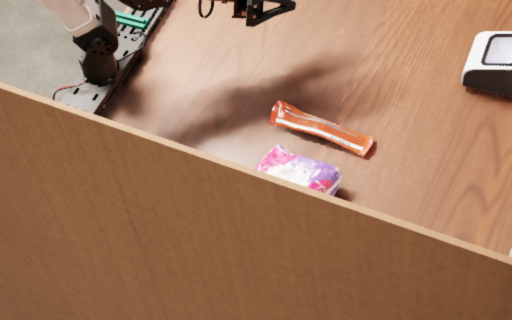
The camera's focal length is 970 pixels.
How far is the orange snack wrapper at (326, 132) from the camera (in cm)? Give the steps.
True size ≈ 18.4 cm
Edge pixels: (272, 111), (368, 149)
Apparent size = √((368 − 272)² + (149 − 111)²) = 103 px
Distance from the camera = focal length × true size ÷ apparent size = 970 × 18.4 ÷ 103 = 173.3 cm
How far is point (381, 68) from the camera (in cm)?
173.0
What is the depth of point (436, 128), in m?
1.642
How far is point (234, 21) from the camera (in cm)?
183.5
